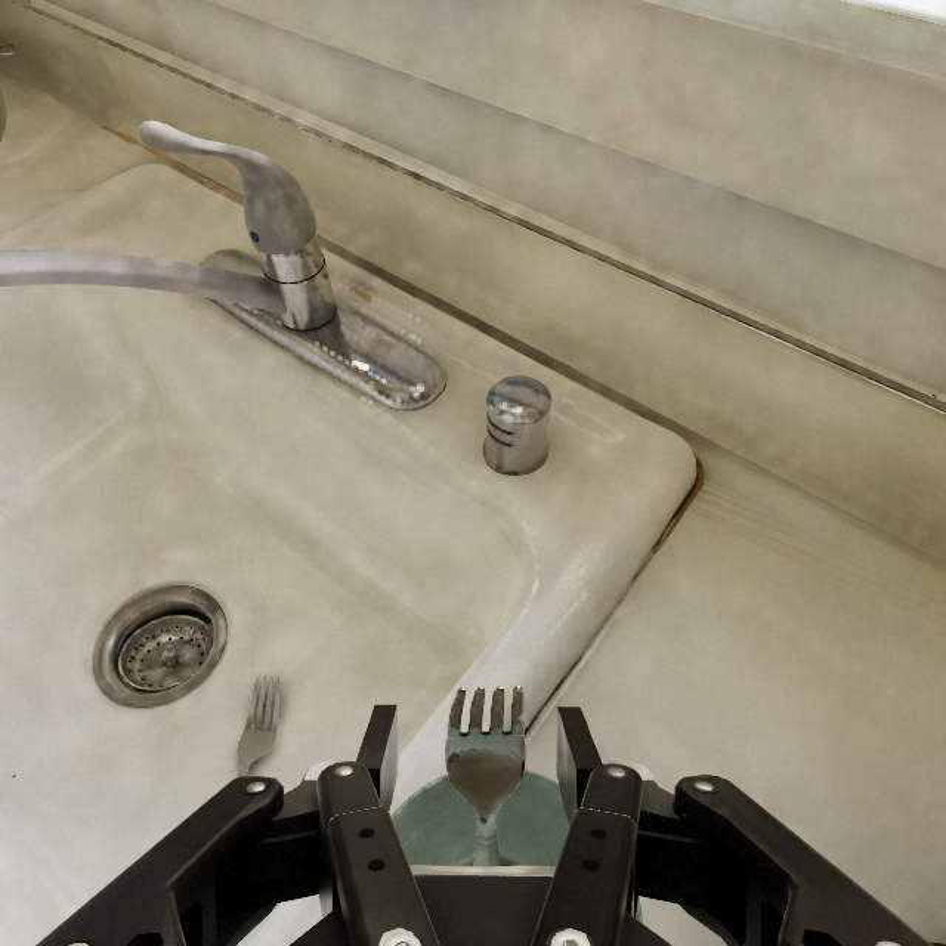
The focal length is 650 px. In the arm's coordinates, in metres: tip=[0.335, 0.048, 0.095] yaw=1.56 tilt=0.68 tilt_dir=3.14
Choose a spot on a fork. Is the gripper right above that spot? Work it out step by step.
Fork: at (472, 767)
Spot straight below the gripper: (478, 754)
Error right in the image ≈ -0.001 m
Error up in the image ≈ -0.003 m
Image right, in the arm's axes = (cos(yaw), sin(yaw)) = (cos(1.56), sin(1.56)) = (0.011, 1.000)
Image up, in the arm's axes = (-sin(yaw), cos(yaw)) = (-1.000, 0.011)
Move = error right × image right + error up × image up = -0.001 × (0.011, 1.000) + (-0.003) × (-1.000, 0.011) = (0.003, -0.001) m
New position = tip + move = (0.335, 0.048) + (0.003, -0.001) = (0.338, 0.047) m
Distance to move = √(0.003² + (-0.001)²) = 0.003 m
Lined up (within 0.02 m)? 0.003 < 0.02, so yes
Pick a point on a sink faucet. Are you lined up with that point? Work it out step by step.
Sink faucet: at (393, 374)
Spot straight below the gripper: (478, 754)
Error right in the image ≈ -0.060 m
Error up in the image ≈ 0.284 m
Image right, in the arm's axes = (cos(yaw), sin(yaw)) = (cos(1.56), sin(1.56)) = (0.011, 1.000)
Image up, in the arm's axes = (-sin(yaw), cos(yaw)) = (-1.000, 0.011)
Move = error right × image right + error up × image up = -0.060 × (0.011, 1.000) + 0.284 × (-1.000, 0.011) = (-0.285, -0.057) m
New position = tip + move = (0.335, 0.048) + (-0.285, -0.057) = (0.050, -0.009) m
Distance to move = √((-0.285)² + (-0.057)²) = 0.291 m
Lined up (within 0.02 m)? 0.291 ≥ 0.02, so no
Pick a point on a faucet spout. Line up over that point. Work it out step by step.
Faucet spout: at (73, 272)
Spot straight below the gripper: (478, 754)
Error right in the image ≈ -0.229 m
Error up in the image ≈ 0.257 m
Image right, in the arm's axes = (cos(yaw), sin(yaw)) = (cos(1.56), sin(1.56)) = (0.011, 1.000)
Image up, in the arm's axes = (-sin(yaw), cos(yaw)) = (-1.000, 0.011)
Move = error right × image right + error up × image up = -0.229 × (0.011, 1.000) + 0.257 × (-1.000, 0.011) = (-0.260, -0.226) m
New position = tip + move = (0.335, 0.048) + (-0.260, -0.226) = (0.075, -0.178) m
Distance to move = √((-0.260)² + (-0.226)²) = 0.344 m
Lined up before moving (within 0.02 m)? 0.344 ≥ 0.02, so no
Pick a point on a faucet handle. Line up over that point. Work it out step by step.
Faucet handle: at (275, 220)
Spot straight below the gripper: (478, 754)
Error right in the image ≈ -0.131 m
Error up in the image ≈ 0.330 m
Image right, in the arm's axes = (cos(yaw), sin(yaw)) = (cos(1.56), sin(1.56)) = (0.011, 1.000)
Image up, in the arm's axes = (-sin(yaw), cos(yaw)) = (-1.000, 0.011)
Move = error right × image right + error up × image up = -0.131 × (0.011, 1.000) + 0.330 × (-1.000, 0.011) = (-0.331, -0.127) m
New position = tip + move = (0.335, 0.048) + (-0.331, -0.127) = (0.004, -0.079) m
Distance to move = √((-0.331)² + (-0.127)²) = 0.355 m
Lined up before moving (within 0.02 m)? 0.355 ≥ 0.02, so no
